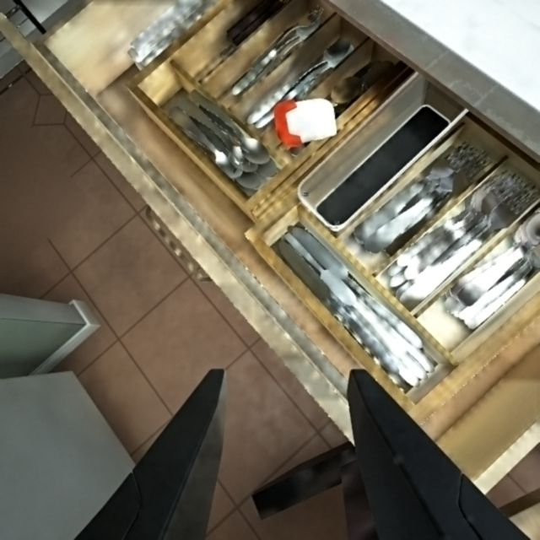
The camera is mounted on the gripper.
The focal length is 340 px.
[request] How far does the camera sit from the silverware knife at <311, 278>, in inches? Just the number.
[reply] 17.3
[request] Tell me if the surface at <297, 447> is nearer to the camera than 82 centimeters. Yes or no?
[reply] No
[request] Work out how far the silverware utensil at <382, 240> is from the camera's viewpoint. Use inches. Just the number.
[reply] 17.4
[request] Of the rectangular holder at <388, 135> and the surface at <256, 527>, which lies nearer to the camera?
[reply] rectangular holder at <388, 135>
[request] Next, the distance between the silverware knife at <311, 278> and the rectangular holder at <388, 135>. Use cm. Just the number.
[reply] 21.6
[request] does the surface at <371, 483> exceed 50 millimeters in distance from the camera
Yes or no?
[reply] Yes
